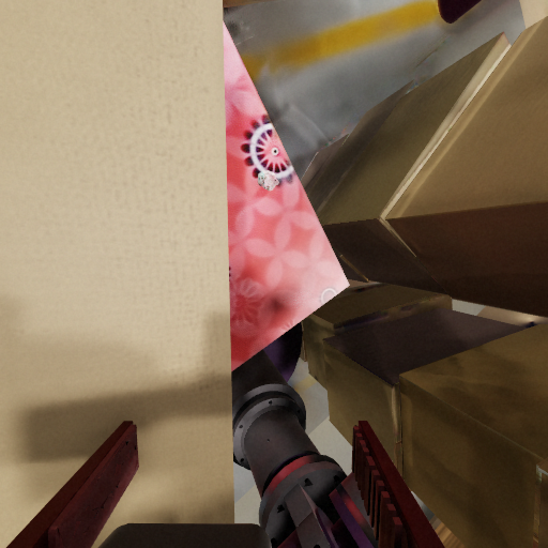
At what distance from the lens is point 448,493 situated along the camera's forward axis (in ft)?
1.51

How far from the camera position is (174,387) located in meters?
0.13

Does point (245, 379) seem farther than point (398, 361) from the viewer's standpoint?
No

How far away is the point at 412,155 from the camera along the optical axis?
53.6 centimetres

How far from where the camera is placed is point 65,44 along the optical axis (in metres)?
0.10

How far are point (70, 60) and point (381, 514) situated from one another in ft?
0.64

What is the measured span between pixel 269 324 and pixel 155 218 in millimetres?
336

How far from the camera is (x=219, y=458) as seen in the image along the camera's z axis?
139mm

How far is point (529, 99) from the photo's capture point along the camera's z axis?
410 mm

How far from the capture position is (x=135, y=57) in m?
0.11

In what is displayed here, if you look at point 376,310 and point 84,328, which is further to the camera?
point 376,310

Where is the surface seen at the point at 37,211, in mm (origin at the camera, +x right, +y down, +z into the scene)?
(-93, -25, 106)

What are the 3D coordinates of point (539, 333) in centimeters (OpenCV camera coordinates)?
(63.2, 14.1, 63.6)

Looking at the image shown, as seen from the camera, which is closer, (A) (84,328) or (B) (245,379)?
(A) (84,328)

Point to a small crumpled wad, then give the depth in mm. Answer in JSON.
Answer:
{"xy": [270, 184], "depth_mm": 381}

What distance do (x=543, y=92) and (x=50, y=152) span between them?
60.7cm

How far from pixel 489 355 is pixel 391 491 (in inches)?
25.27

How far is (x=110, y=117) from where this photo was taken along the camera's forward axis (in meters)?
0.11
